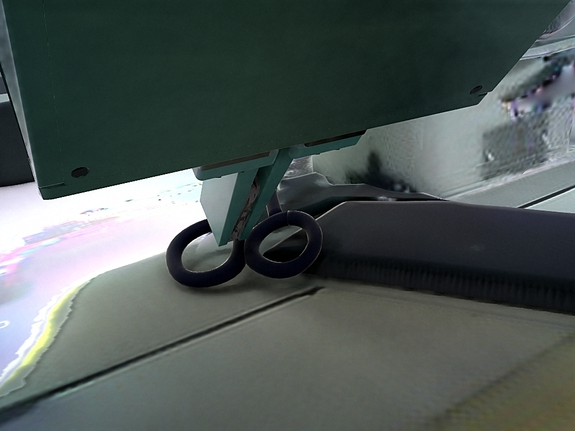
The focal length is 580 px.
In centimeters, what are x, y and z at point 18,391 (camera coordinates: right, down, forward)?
(-9.0, 5.9, 19.4)

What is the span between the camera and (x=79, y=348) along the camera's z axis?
0.710 ft

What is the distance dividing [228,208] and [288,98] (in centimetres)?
8.0

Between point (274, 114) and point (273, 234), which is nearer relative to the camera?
point (274, 114)

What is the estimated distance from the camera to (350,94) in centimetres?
16.2

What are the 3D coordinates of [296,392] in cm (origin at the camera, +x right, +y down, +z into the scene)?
(0.3, 5.5, 18.1)

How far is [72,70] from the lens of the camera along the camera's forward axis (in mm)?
111

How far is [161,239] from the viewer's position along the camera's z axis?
12.27 inches

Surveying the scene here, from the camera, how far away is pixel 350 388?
18.1 centimetres

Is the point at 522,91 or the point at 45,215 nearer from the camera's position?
the point at 522,91

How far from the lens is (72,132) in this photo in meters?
0.127

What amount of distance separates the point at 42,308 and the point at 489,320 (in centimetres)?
18.3

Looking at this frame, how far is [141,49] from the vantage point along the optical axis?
0.113 meters

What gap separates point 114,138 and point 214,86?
0.086 ft

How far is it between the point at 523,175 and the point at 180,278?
228 millimetres

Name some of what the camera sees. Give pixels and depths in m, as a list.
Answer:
- scissors [239,254]: 0.254 m

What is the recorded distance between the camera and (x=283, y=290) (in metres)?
0.245

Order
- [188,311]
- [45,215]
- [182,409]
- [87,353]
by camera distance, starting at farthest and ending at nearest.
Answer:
[45,215] > [188,311] > [87,353] > [182,409]
